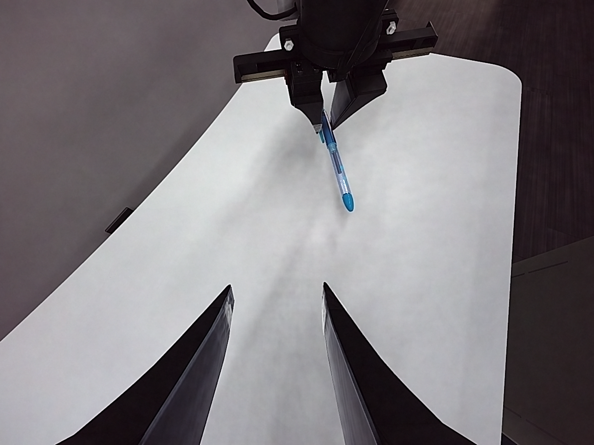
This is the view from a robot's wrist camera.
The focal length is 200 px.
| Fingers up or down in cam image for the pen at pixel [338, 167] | Up |
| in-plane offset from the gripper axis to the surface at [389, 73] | 185mm right; 126mm up |
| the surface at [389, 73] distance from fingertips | 429mm |
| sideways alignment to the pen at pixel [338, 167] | 60mm right |
